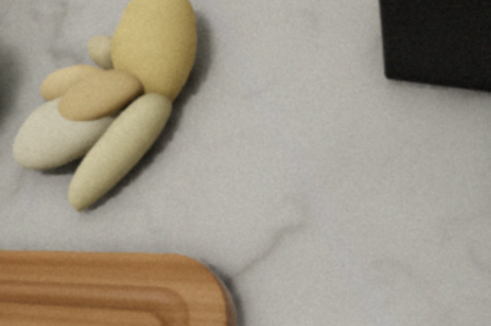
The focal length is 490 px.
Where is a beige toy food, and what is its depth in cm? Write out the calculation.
Position in the image: (146, 68)
Endpoints: (47, 168), (193, 11)
Size in the image = sqrt((193 - 47)^2 + (168 - 11)^2) = 214 px
True size: about 10.6 cm
Distance = focal length * true size / size in the image = 490 * 10.6 / 214 = 24.3 cm
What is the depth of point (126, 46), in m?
0.234
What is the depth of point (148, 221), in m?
0.219
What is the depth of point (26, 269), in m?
0.208
